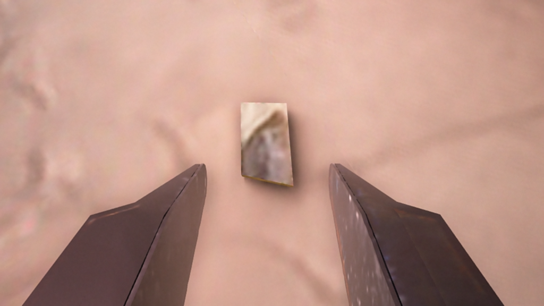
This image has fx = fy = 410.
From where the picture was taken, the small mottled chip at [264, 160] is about 4.5 inches away.
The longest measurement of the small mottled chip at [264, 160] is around 0.9 inches.
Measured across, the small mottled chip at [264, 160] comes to 0.5 inches.
